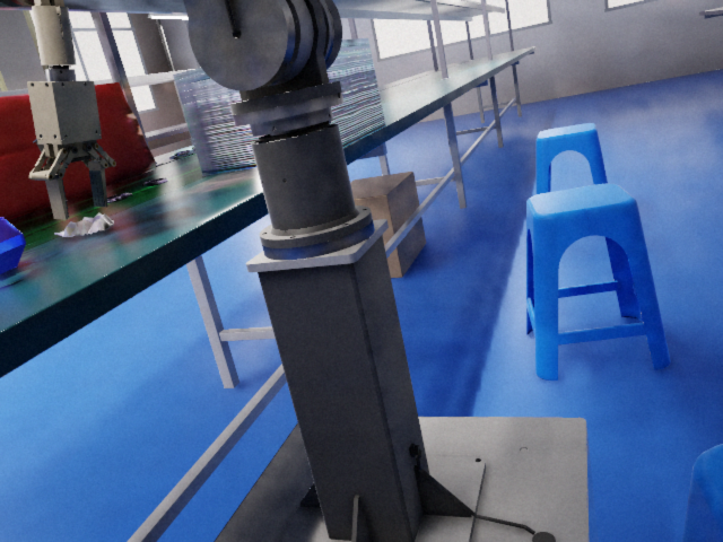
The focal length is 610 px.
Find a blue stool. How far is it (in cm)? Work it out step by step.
Pixel: (546, 225)
Endpoints: (572, 188), (597, 340)
Apparent size = sqrt((597 - 572)^2 + (340 - 188)^2) = 154 px
Physical size: about 42.7 cm
Depth = focal length * physical size / apparent size = 610 * 42.7 / 154 = 169.1 cm
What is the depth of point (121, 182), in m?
1.543
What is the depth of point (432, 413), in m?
1.629
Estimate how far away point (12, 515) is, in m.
1.581
